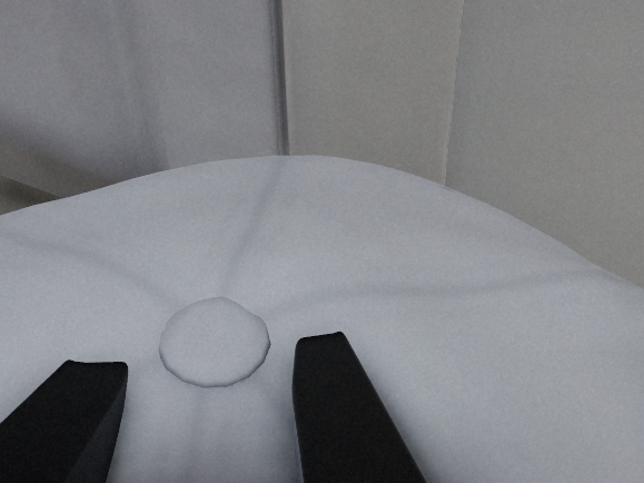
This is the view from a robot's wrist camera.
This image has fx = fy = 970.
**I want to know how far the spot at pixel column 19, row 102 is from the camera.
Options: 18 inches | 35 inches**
18 inches

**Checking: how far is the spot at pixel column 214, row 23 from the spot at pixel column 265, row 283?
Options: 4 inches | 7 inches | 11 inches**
11 inches

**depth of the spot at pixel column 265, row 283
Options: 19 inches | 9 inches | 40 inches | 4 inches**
4 inches

